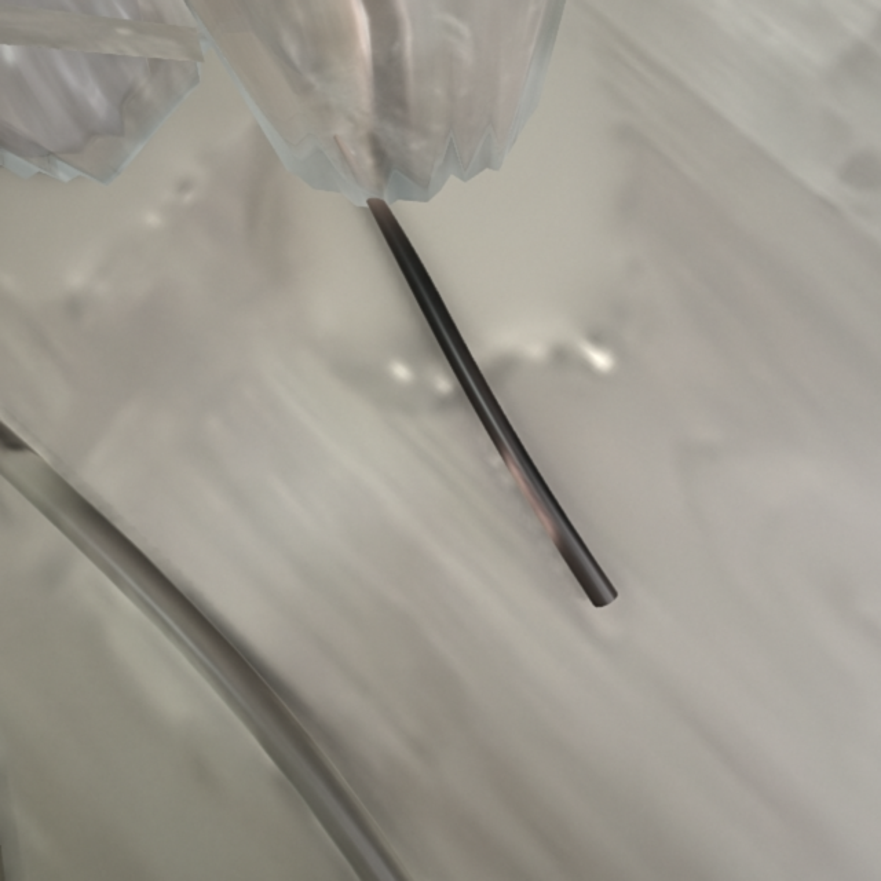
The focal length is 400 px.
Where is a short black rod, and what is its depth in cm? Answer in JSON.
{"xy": [604, 596], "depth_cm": 12.9}
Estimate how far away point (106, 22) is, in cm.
10.5
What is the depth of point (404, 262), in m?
0.146
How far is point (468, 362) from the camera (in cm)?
14.0
